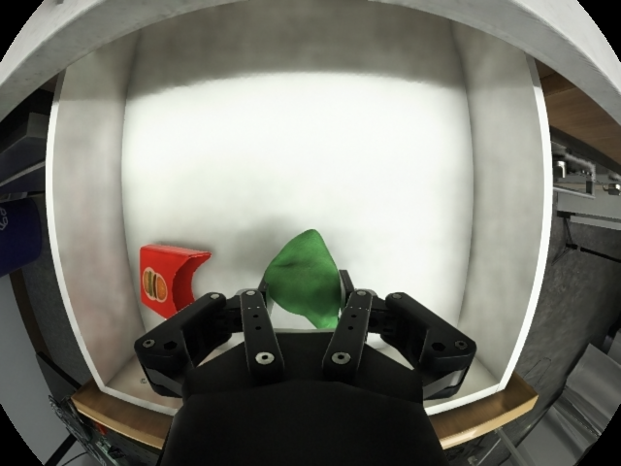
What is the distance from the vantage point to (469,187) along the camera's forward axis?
0.21m

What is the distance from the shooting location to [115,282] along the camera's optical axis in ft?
0.62

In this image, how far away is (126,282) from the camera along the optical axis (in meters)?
0.21

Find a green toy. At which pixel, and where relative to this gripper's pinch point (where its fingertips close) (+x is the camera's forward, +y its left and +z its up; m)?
[318, 290], offset (-0.035, -0.007, 0.002)

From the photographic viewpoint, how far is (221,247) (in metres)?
0.21

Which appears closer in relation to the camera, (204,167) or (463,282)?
(204,167)

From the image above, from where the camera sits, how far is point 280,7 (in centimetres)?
17.4

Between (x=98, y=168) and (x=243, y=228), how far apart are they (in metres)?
0.16

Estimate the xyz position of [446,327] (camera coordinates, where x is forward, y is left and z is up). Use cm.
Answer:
(8.8, -5.8, -4.0)

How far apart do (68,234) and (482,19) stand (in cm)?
29.6

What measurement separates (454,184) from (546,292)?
5.518 feet

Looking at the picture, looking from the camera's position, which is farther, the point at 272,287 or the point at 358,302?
the point at 272,287

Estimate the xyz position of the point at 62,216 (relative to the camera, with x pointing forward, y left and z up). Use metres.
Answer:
(0.122, 0.198, 0.013)

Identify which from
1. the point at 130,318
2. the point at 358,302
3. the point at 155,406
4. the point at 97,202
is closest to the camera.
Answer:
the point at 358,302

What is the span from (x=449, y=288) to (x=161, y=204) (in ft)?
1.00

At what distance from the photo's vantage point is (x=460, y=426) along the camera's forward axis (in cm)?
12.3

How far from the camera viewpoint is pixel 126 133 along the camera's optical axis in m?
0.19

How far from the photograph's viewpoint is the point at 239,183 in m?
0.20
